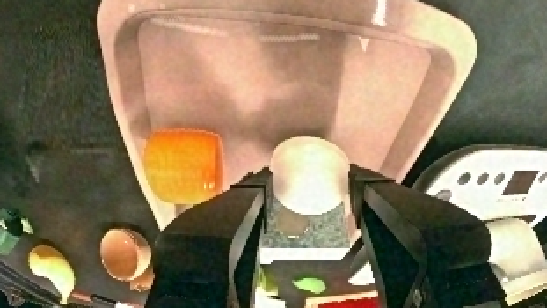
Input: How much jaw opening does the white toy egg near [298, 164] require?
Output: 3.1 cm
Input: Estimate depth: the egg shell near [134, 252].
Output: 24.6 cm
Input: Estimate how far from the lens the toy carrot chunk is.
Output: 12.9 cm
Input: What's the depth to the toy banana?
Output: 23.8 cm
